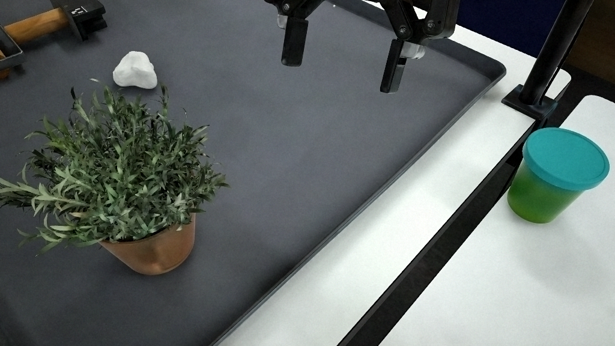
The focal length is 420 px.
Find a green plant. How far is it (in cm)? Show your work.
Position in the image: (148, 238)
Endpoints: (36, 130), (194, 234)
Apparent span = √((194 - 36)² + (234 - 130)²) = 189 px
Actual span ≈ 14.3 cm
Depth = focal length · actual span / apparent span = 420 · 14.3 / 189 = 31.8 cm
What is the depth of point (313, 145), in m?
0.48
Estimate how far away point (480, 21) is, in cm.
180.0
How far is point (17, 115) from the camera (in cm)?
50.3
